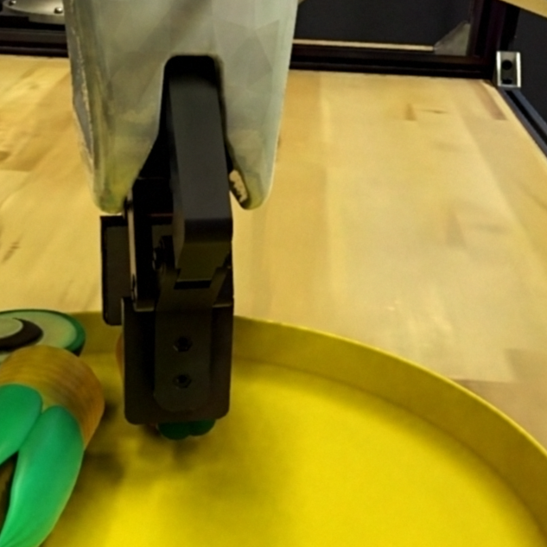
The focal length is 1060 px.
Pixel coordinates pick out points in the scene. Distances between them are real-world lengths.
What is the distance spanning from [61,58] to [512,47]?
1.288 ft

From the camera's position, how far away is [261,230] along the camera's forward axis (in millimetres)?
558

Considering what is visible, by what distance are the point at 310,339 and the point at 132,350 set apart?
10.4cm

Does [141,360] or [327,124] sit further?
[327,124]

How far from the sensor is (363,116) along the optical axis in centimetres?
80.1

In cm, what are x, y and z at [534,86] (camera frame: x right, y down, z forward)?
(34.9, -24.9, 144.7)

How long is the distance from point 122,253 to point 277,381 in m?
0.08

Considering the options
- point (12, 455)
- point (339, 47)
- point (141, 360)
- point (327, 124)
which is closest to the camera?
point (12, 455)

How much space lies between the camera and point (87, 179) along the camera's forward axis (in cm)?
29.4

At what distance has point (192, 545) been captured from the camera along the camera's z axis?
0.30 m

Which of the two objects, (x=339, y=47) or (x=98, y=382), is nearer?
(x=98, y=382)

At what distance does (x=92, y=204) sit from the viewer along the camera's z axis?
0.58m

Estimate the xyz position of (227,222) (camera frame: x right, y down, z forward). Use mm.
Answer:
(-11, -12, 251)

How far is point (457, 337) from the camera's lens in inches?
17.69

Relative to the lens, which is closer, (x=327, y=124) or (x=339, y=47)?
(x=327, y=124)

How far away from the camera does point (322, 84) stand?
0.90 metres

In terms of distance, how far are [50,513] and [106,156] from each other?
0.10 meters

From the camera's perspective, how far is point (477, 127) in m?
0.79

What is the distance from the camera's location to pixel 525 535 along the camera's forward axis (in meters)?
0.31

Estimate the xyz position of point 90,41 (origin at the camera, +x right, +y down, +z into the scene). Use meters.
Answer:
(-0.044, -0.055, 0.254)

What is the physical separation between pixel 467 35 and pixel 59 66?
35.2cm

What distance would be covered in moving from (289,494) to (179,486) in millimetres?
34

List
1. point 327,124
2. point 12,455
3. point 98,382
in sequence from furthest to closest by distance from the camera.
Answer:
1. point 327,124
2. point 98,382
3. point 12,455
